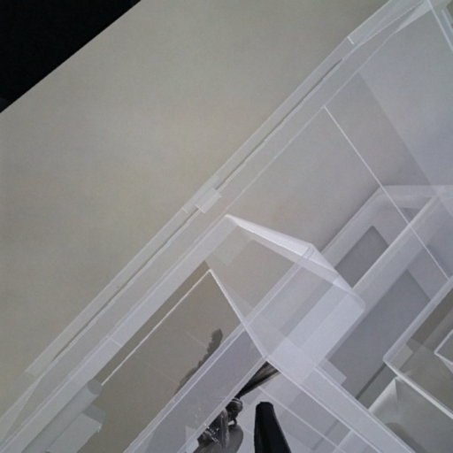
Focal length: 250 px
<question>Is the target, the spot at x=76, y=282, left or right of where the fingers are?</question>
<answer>left</answer>
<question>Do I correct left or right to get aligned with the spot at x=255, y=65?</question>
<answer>Pretty sure it's right.</answer>
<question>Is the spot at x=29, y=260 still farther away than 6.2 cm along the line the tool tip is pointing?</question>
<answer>Yes.</answer>
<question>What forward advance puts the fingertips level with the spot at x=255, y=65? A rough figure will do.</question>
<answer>About 0.21 m, forward only.</answer>
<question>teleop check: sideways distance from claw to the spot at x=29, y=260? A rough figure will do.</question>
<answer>0.18 m left, approximately.</answer>
